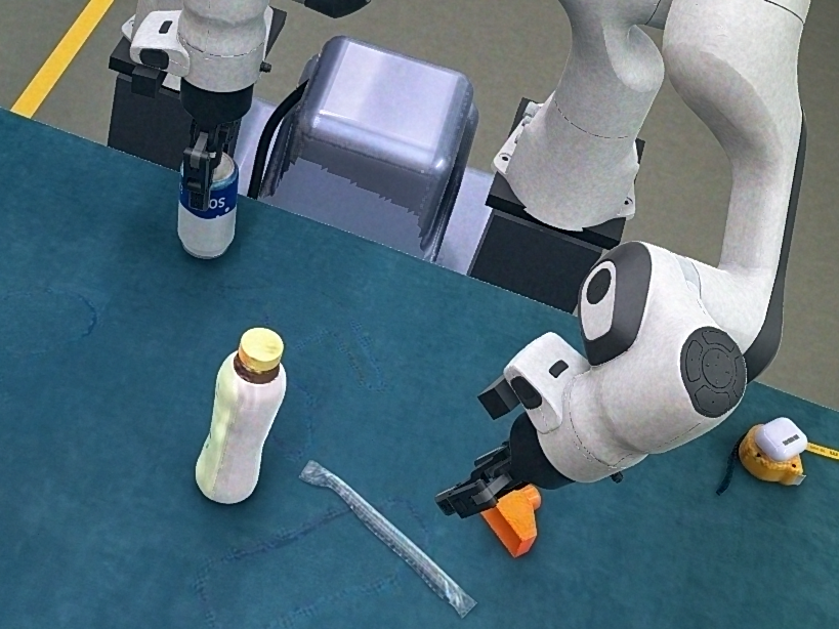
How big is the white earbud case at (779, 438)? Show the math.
True size: about 4.6 cm
Edges: (771, 421), (789, 457)
Size in the image = sqrt((789 - 771)^2 + (457 - 421)^2) = 40 px
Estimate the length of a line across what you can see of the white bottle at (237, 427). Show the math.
True size: about 5.4 cm
Edges: (212, 421), (267, 435)
Size in the image = sqrt((267 - 212)^2 + (435 - 421)^2) = 57 px
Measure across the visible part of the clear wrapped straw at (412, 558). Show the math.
True size: about 22.4 cm
Edges: (305, 466), (471, 609)
Size in the image = sqrt((471 - 305)^2 + (609 - 466)^2) = 219 px
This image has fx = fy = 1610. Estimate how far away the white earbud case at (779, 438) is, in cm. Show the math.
Depth = focal length * true size / size in the image = 1610 * 4.6 / 40 = 185.1 cm
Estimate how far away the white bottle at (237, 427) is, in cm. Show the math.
Depth = focal length * true size / size in the image = 1610 * 5.4 / 57 = 152.5 cm
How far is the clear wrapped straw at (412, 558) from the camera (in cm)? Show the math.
Depth = focal length * true size / size in the image = 1610 * 22.4 / 219 = 164.7 cm
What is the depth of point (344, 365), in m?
1.773
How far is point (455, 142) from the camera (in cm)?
202.4
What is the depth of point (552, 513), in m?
1.696
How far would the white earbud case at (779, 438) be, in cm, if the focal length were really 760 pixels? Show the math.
Depth = focal length * true size / size in the image = 760 * 4.6 / 40 = 87.4 cm
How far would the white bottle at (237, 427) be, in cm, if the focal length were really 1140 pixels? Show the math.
Depth = focal length * true size / size in the image = 1140 * 5.4 / 57 = 108.0 cm
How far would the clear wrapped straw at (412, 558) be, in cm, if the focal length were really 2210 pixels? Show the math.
Depth = focal length * true size / size in the image = 2210 * 22.4 / 219 = 226.0 cm
